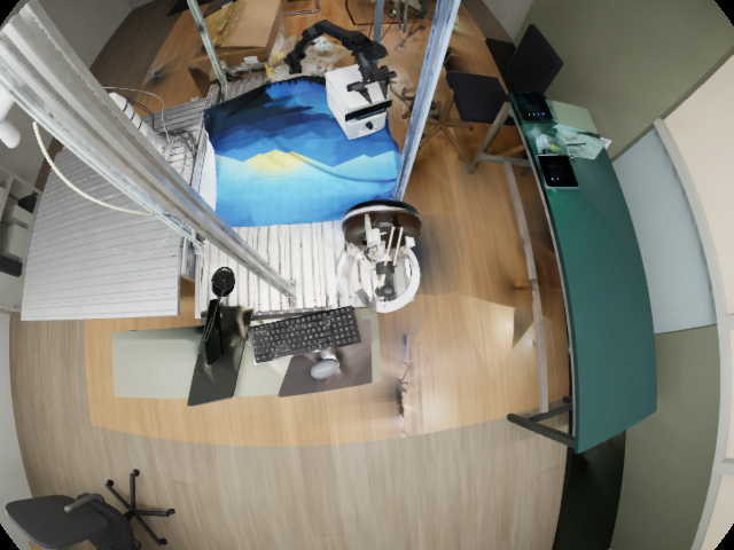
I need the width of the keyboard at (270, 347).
approximately 5.1 inches
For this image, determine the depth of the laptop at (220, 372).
approximately 37.1 inches
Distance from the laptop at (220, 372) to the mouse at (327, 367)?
approximately 15.0 inches
